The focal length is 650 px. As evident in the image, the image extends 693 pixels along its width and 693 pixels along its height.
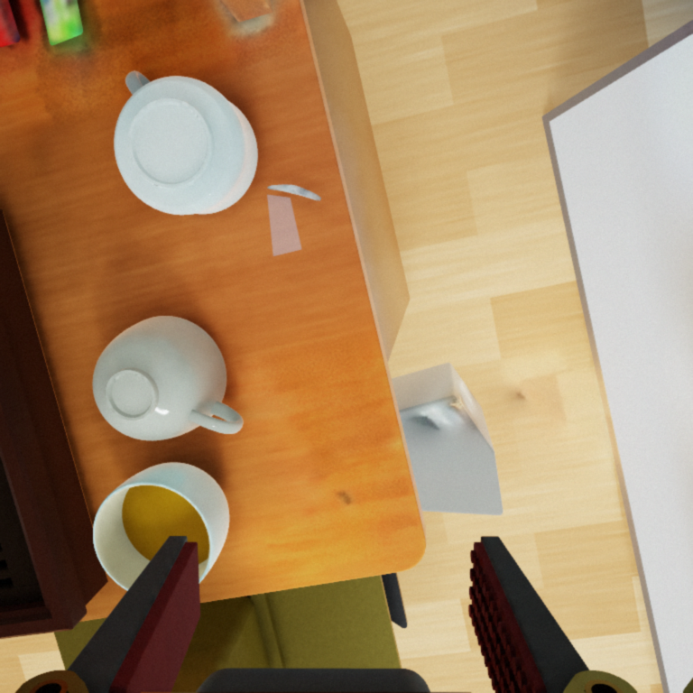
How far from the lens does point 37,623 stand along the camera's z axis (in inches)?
13.03

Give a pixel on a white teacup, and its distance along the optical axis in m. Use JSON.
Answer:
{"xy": [182, 124], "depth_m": 0.291}

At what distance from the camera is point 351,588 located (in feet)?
2.905

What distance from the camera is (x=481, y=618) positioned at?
0.155m

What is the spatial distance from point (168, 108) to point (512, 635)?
10.11 inches

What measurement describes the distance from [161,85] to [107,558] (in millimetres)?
231

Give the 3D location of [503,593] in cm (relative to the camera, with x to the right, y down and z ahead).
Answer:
(3.5, 5.5, 14.4)

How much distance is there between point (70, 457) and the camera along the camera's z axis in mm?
360

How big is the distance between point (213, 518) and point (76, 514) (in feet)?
0.300

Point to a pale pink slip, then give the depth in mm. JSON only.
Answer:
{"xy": [282, 214], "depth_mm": 327}

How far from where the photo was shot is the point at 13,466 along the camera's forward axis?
1.041ft

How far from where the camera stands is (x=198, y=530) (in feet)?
1.119

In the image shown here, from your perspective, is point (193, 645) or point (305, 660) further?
point (305, 660)

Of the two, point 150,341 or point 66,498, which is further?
point 66,498

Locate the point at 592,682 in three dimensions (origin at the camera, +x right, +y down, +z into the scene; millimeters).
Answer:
(41, 56, 107)

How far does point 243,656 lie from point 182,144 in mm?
722

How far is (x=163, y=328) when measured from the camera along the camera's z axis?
0.327m

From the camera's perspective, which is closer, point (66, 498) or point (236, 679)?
point (236, 679)

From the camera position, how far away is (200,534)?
341 mm
